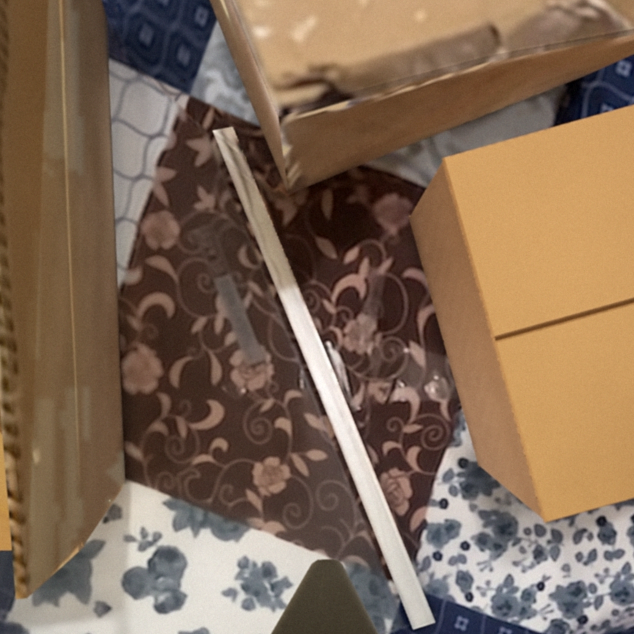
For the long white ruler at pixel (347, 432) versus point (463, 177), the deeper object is the long white ruler at pixel (347, 432).
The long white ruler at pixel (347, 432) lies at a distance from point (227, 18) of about 228mm.
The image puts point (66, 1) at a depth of 276mm.
